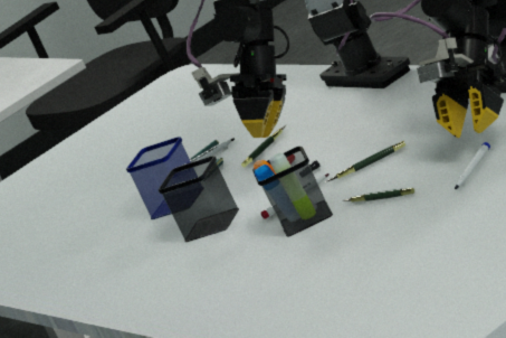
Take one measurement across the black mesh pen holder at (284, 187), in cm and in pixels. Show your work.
Real size ≈ 7.7 cm
Opposite edges: (270, 203), (316, 180)
Size in pixels = √((316 - 270)² + (203 - 180)²) = 51 px
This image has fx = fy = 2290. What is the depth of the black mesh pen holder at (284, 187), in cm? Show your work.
Depth = focal length · real size / size in pixels = 2290 · 7.7 / 51 = 345.7 cm
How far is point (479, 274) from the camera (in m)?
3.014
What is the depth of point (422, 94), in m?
3.783
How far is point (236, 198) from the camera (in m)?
3.726
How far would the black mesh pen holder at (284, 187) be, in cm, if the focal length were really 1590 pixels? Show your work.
Depth = focal length · real size / size in pixels = 1590 · 7.7 / 51 = 240.1 cm
